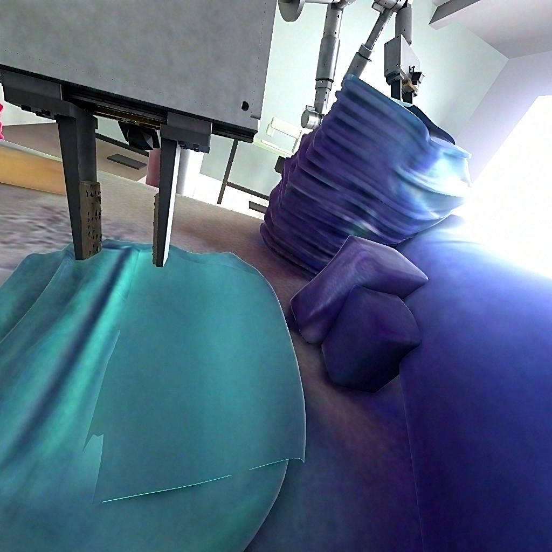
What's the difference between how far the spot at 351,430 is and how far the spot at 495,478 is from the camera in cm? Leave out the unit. 13.0
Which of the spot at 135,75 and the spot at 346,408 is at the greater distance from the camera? spot at 346,408
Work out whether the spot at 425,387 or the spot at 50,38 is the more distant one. spot at 425,387
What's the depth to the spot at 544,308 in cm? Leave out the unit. 20.2
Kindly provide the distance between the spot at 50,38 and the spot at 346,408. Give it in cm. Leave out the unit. 34.7
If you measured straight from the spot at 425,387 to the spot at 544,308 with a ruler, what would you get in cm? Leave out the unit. 11.3
